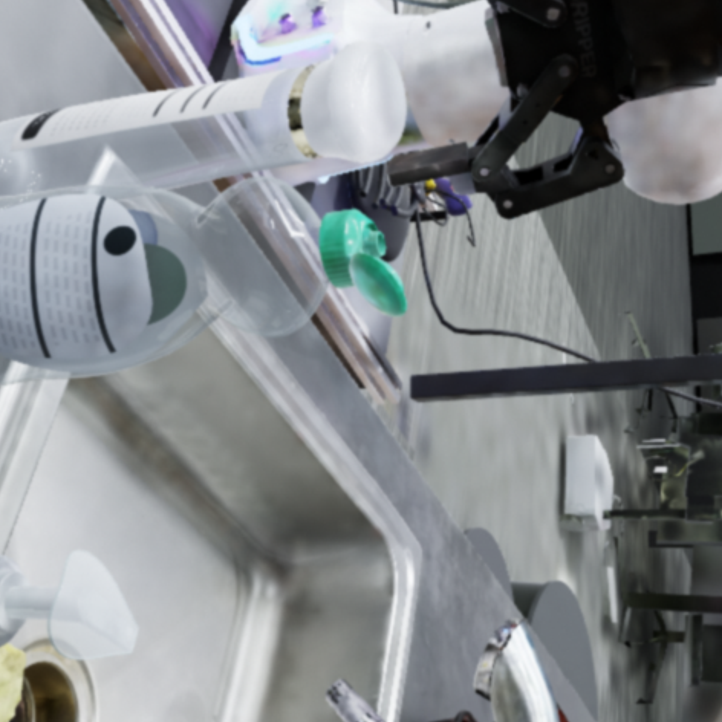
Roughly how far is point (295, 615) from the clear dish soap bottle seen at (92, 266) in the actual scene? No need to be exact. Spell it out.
Sixty-three centimetres.
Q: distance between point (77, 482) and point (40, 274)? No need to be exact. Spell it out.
Thirty-seven centimetres.
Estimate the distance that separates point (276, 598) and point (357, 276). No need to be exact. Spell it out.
Sixty-seven centimetres.
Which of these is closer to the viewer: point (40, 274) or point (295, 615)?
Point (40, 274).
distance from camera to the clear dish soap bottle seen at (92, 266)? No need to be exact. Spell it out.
Forty-eight centimetres.
